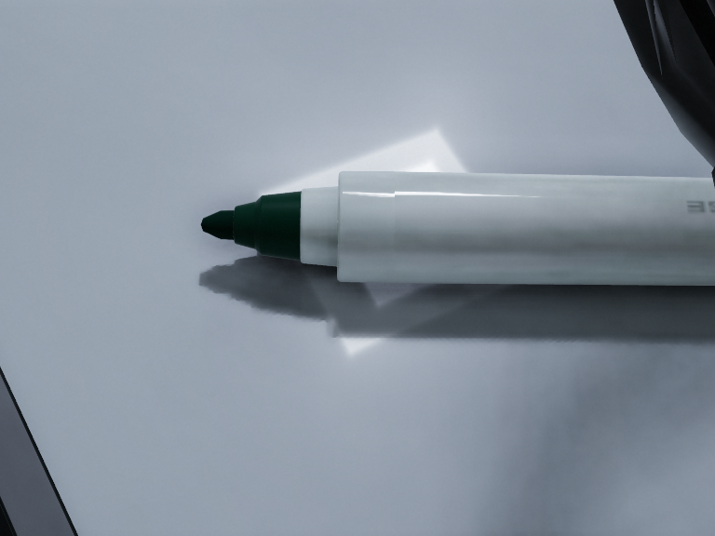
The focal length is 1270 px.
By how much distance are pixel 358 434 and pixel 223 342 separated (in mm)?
27

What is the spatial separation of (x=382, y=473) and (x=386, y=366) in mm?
19

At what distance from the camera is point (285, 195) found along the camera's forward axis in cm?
20.9

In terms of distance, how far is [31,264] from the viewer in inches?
8.49

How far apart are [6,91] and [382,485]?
0.344 feet

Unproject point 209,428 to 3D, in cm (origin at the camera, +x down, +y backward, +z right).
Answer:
(2.5, -19.9, -2.3)

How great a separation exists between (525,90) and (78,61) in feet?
0.279

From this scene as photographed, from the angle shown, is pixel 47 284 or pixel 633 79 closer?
pixel 47 284

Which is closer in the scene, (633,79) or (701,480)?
(701,480)

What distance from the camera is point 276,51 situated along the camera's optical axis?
0.244m

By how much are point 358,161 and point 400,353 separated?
0.040 m

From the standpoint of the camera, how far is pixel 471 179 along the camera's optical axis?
0.680 feet

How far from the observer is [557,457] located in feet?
0.648

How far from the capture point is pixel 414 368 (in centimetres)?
20.6

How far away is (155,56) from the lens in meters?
0.243

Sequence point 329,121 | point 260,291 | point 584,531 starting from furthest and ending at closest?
point 329,121
point 260,291
point 584,531

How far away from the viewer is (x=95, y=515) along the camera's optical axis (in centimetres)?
19.0

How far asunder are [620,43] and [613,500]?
0.097m

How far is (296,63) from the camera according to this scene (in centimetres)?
24.2

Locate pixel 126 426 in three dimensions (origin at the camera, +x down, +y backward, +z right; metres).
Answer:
(0.025, -0.199, -0.036)

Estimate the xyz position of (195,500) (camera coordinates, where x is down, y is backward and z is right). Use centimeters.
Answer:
(3.5, -19.2, -2.5)

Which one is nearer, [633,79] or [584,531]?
[584,531]

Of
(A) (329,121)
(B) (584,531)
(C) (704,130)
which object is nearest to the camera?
(C) (704,130)
